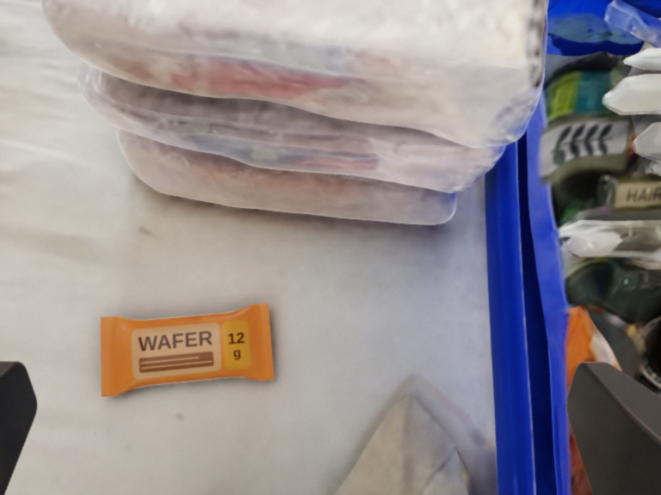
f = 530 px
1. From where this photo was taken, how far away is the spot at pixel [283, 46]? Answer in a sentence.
In camera coordinates, the spot at pixel [283, 46] has a depth of 181 mm.
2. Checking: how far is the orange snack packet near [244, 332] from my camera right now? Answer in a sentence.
The camera sees the orange snack packet near [244, 332] at a depth of 303 mm.
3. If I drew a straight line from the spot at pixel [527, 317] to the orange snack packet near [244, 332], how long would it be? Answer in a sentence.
The actual distance between the spot at pixel [527, 317] and the orange snack packet near [244, 332] is close to 174 mm.
